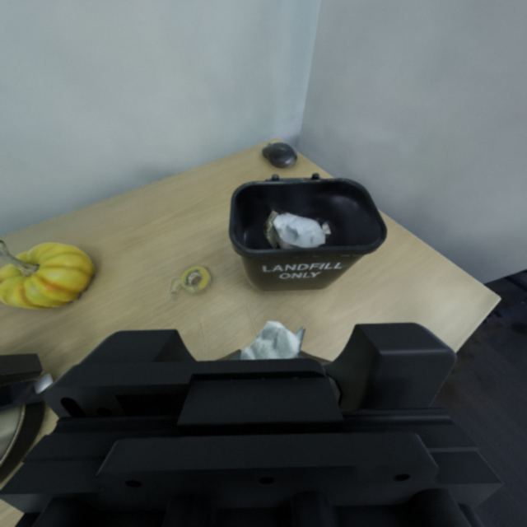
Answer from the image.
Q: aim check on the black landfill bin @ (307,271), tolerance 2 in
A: no
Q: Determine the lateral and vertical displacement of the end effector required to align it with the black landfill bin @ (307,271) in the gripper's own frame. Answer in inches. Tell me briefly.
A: Go 2.4 in right and 0.9 in up.
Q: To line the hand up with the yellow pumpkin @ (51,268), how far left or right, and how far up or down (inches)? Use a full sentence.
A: To line the gripper up with the yellow pumpkin, it should move 14.5 in left and 0.3 in up.
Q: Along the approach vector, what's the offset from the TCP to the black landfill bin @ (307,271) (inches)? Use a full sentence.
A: The approach depth from the fingertips to the black landfill bin @ (307,271) is about 4.5 in.
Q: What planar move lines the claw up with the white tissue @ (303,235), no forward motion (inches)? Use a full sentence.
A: Lining up the fingers on the white tissue @ (303,235) means moving them 2.5 in right and 2.5 in up.
